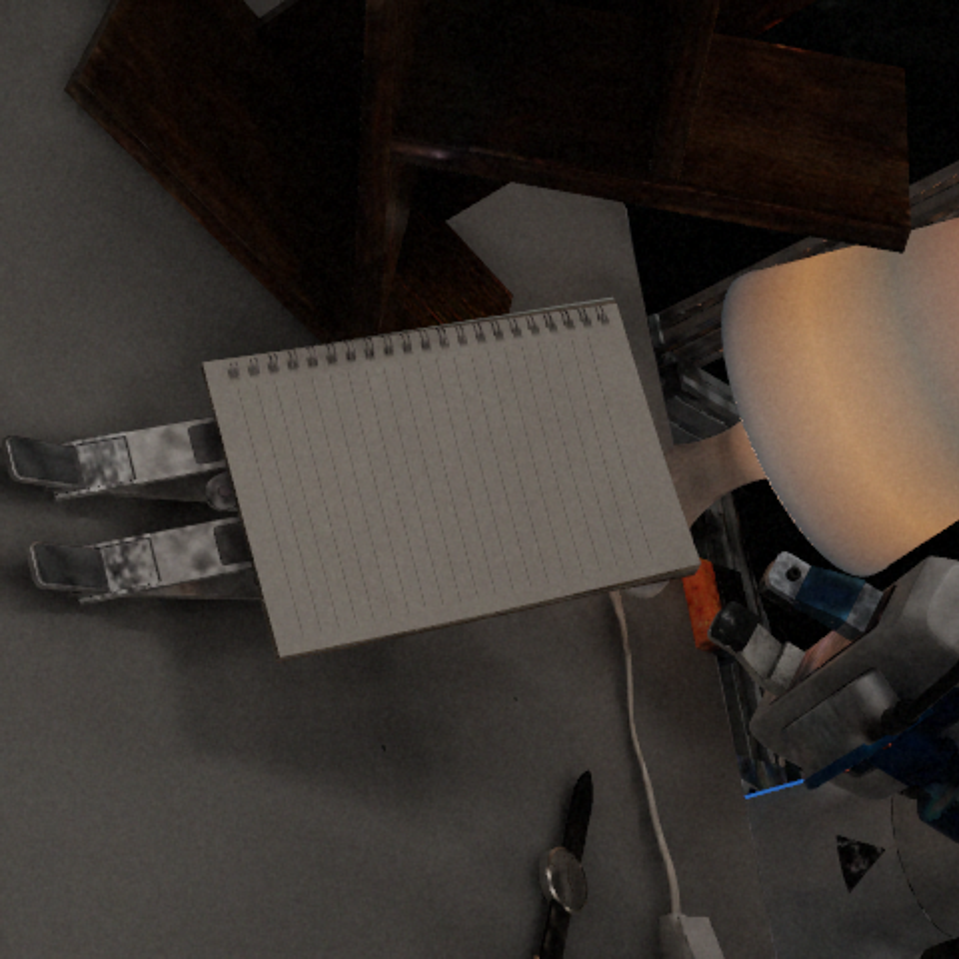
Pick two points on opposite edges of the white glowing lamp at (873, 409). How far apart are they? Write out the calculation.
Actual size ~ 17.3 cm
Edge pixels: (821, 253), (919, 545)
Size in pixels = sqrt((919 - 821)**2 + (545 - 253)**2) = 308 px
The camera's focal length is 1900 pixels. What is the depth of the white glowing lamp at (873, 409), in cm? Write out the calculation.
Depth = focal length * actual size / size in pixels = 1900 * 17.3 / 308 = 106.7 cm
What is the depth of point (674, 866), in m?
1.08
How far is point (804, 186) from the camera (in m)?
0.90
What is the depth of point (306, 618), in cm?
77.8
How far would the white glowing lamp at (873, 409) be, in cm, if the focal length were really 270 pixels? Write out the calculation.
Depth = focal length * actual size / size in pixels = 270 * 17.3 / 308 = 15.2 cm
